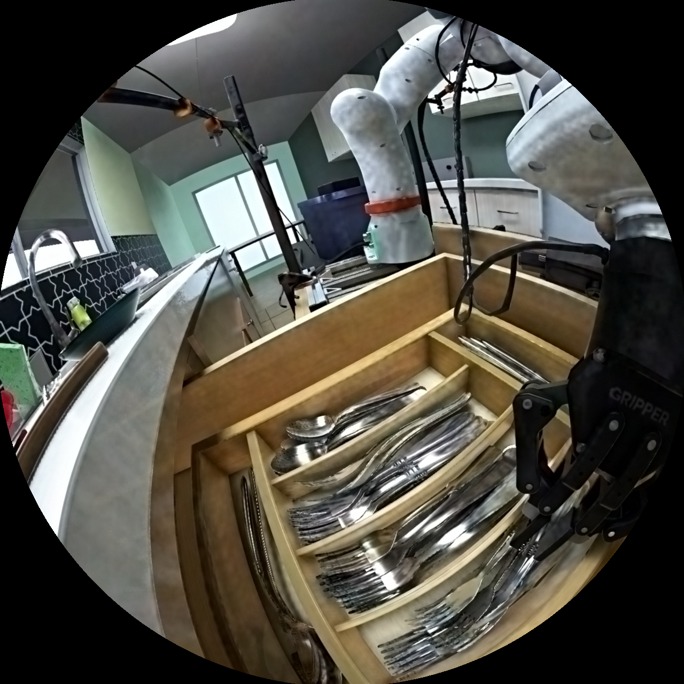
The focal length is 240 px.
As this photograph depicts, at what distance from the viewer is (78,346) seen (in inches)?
4.64

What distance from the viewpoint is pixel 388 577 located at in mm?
106

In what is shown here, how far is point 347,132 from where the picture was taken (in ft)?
1.036

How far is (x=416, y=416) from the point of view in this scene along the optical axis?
0.701 ft

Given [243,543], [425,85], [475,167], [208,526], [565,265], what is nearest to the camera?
[565,265]

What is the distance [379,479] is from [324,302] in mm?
371

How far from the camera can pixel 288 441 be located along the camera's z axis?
228mm

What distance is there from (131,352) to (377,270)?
0.520m

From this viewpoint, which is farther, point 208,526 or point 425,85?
point 425,85

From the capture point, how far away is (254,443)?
20.4 centimetres

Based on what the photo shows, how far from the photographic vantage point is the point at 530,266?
137 mm

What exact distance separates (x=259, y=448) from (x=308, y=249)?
1068 millimetres

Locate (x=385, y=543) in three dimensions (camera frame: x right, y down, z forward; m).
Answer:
(0.032, 0.149, 0.130)

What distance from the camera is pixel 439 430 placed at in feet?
0.597

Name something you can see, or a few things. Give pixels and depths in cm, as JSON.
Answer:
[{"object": "silver utensil", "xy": [471, 495], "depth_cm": 13.6}, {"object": "brown wooden utensil", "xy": [81, 377], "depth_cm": 7.9}, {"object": "dark teal small dish", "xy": [111, 317], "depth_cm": 14.3}]

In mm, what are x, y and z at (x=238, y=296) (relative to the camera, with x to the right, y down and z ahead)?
(-506, -221, 1077)

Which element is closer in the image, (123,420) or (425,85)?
(123,420)

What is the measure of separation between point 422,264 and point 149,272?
129.8 centimetres
